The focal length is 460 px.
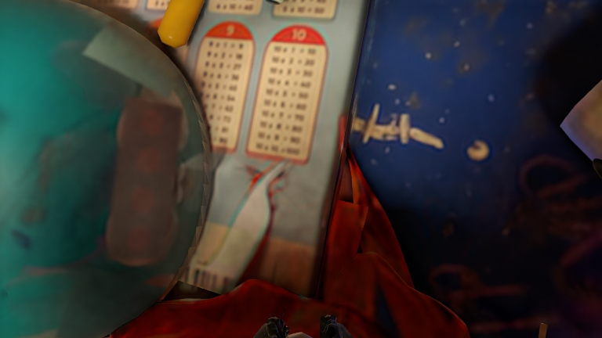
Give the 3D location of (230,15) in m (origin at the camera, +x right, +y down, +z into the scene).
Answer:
(-0.031, -0.069, 0.206)

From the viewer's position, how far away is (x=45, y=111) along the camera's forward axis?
13.8 centimetres

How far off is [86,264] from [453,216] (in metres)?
0.132

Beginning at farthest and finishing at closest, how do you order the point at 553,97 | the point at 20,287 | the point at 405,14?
the point at 405,14
the point at 553,97
the point at 20,287

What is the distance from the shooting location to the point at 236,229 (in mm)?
193

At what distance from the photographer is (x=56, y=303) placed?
0.153 meters

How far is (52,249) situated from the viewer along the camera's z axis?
5.60 inches

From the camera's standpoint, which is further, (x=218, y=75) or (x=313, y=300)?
(x=218, y=75)

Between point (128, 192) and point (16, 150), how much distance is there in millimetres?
35

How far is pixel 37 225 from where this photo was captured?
13.8 centimetres

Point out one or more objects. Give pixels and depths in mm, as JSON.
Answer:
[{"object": "yellow marker pen", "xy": [181, 14], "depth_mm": 199}]

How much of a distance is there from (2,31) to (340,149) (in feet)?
0.396

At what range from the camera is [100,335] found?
18.6cm

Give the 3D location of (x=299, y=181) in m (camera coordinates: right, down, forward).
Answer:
(-0.001, 0.005, 0.187)

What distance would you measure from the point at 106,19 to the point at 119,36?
0.014 meters

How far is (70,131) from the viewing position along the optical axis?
14.1 cm

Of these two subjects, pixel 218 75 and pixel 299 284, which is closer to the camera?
pixel 299 284

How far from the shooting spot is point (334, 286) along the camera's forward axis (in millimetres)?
176
